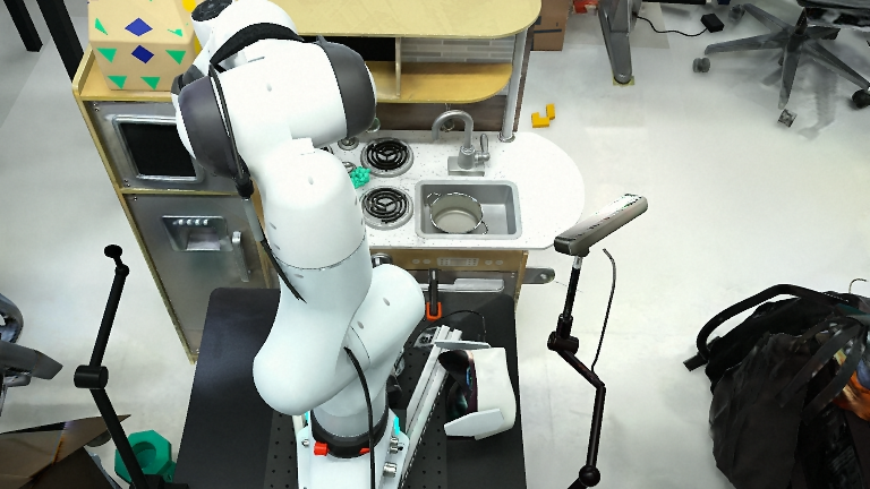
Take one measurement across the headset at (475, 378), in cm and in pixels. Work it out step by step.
Actual size ≈ 16.2 cm
Edge pixels: (471, 342), (482, 437)
Apparent size = √((482 - 471)² + (437 - 342)²) = 96 px
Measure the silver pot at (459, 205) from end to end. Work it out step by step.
Actual size ≈ 13.2 cm
Edge pixels: (429, 213), (483, 213)
Apparent size = 483 - 429 = 54 px
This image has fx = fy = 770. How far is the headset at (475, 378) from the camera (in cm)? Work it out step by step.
Depth = focal length · actual size / apparent size = 770 · 16.2 / 96 = 129.9 cm
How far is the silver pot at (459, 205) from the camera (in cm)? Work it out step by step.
Depth = focal length · actual size / apparent size = 770 · 13.2 / 54 = 188.2 cm
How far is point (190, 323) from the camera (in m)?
2.047
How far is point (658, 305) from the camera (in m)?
2.399
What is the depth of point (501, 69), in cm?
181.0
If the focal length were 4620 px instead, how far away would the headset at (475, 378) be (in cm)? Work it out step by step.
Depth = focal length · actual size / apparent size = 4620 · 16.2 / 96 = 779.6 cm
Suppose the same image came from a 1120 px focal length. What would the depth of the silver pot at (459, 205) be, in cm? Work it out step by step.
Depth = focal length · actual size / apparent size = 1120 · 13.2 / 54 = 273.8 cm
